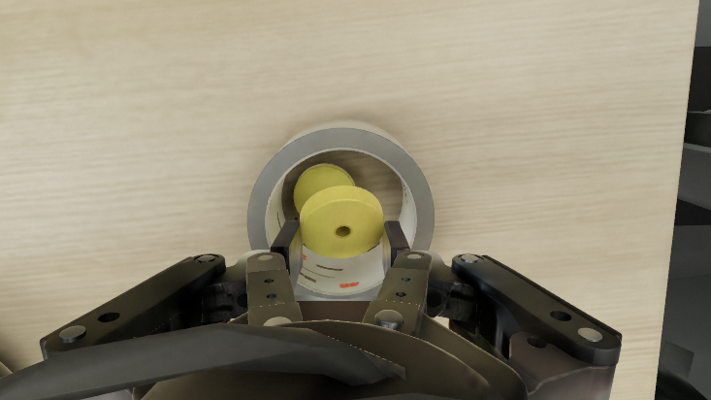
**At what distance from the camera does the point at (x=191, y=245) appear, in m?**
The camera is 0.271 m from the point at (x=191, y=245).

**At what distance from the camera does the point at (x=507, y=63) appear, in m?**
The camera is 0.246 m from the point at (x=507, y=63).

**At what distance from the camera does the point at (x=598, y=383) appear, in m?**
The camera is 0.101 m from the point at (x=598, y=383).

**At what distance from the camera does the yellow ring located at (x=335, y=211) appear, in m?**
The camera is 0.182 m from the yellow ring located at (x=335, y=211).

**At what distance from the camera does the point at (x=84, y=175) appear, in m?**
The camera is 0.259 m from the point at (x=84, y=175).

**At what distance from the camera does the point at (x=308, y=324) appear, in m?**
The camera is 0.065 m from the point at (x=308, y=324).

